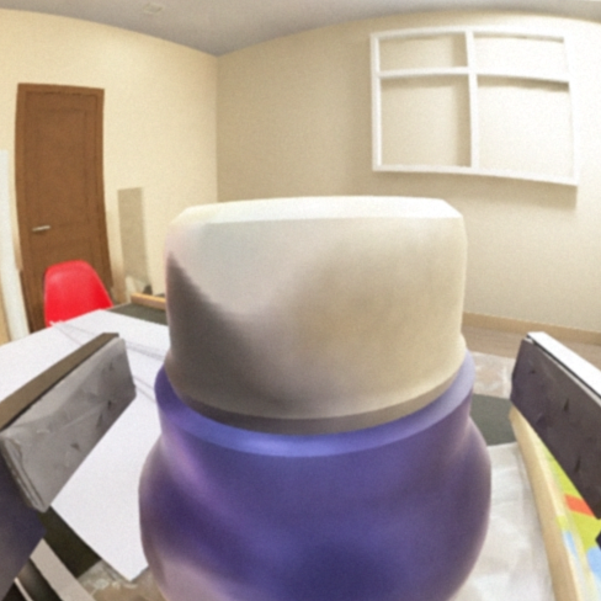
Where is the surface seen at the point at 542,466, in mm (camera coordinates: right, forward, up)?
(195, 225, -133)

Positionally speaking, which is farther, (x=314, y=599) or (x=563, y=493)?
(x=563, y=493)

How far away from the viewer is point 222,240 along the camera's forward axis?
4.1 centimetres

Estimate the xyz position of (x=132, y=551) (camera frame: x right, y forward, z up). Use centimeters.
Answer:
(-16.7, 26.6, -24.0)

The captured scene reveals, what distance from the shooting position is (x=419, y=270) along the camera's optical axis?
43 millimetres

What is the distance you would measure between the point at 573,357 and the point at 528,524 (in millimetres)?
243

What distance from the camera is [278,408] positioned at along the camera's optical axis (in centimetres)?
4.3

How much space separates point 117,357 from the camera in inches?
2.70

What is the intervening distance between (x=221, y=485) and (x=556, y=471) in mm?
327

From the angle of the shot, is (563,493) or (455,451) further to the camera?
(563,493)

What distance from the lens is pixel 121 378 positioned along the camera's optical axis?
0.069 meters

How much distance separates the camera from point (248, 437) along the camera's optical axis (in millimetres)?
44

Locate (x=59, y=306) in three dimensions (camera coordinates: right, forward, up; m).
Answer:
(-1.254, 1.602, -0.019)

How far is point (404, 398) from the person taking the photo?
0.045m

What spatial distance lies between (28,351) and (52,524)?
1.990 feet

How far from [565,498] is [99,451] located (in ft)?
1.738

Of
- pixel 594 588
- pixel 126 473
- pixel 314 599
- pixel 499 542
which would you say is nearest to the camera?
pixel 314 599

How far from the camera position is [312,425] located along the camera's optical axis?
4.3cm

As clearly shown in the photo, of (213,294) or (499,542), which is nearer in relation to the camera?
(213,294)

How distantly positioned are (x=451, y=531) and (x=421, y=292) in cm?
4.0

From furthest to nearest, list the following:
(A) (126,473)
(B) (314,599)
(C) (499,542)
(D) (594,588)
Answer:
1. (A) (126,473)
2. (C) (499,542)
3. (D) (594,588)
4. (B) (314,599)

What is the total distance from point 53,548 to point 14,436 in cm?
38.1

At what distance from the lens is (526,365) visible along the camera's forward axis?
6.3 centimetres
